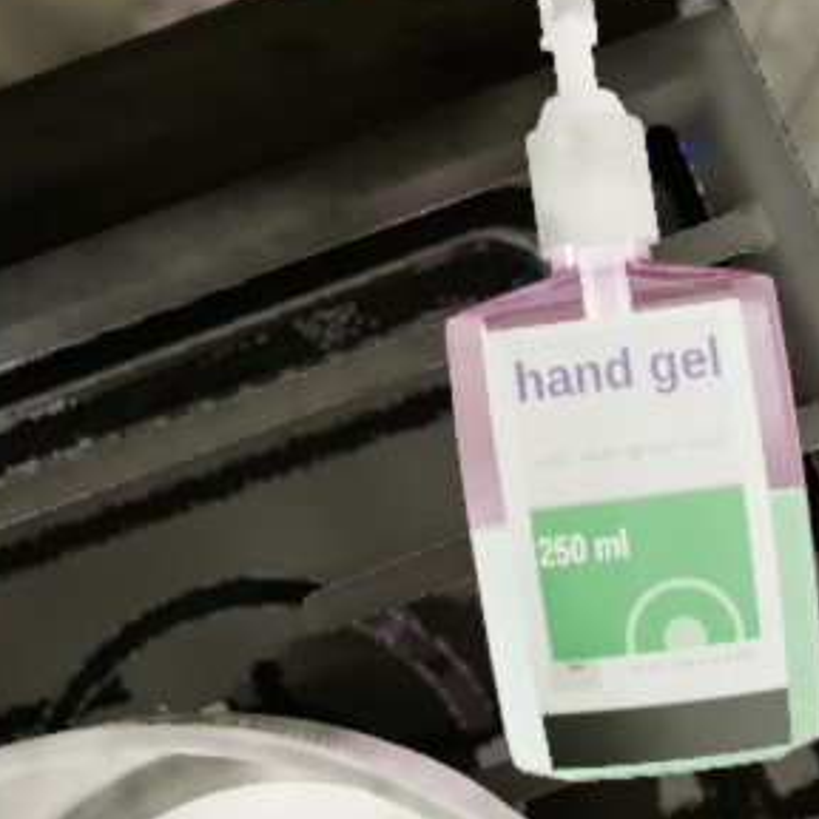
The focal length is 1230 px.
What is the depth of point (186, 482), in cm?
36.1
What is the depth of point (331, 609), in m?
0.291
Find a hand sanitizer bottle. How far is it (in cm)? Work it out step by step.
Location: (612, 464)
Edge pixels: (600, 242), (675, 772)
Span in pixels = √((675 - 600)² + (772 - 242)²) = 535 px
Real span ≈ 10.9 cm
Distance = focal length · real span / span in pixels = 1230 · 10.9 / 535 = 25.1 cm
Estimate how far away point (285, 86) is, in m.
0.310
